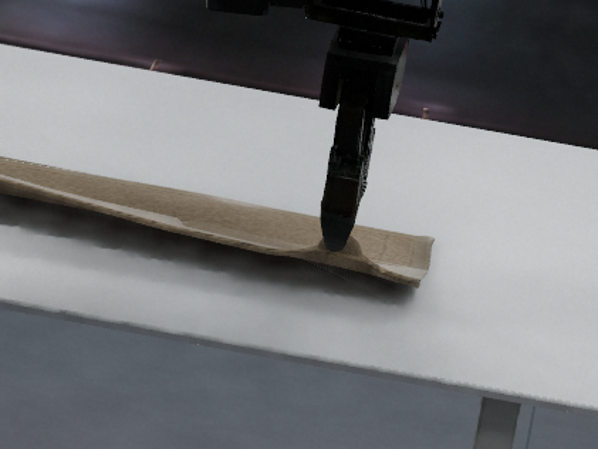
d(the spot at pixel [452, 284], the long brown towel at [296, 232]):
0.5 feet
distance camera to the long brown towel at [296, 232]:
7.8 feet
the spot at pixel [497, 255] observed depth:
8.0 feet
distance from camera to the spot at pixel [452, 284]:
7.7 feet
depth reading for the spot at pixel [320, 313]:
7.4 feet
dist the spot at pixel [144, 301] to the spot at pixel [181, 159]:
1.1 feet
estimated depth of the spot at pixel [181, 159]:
8.3 feet
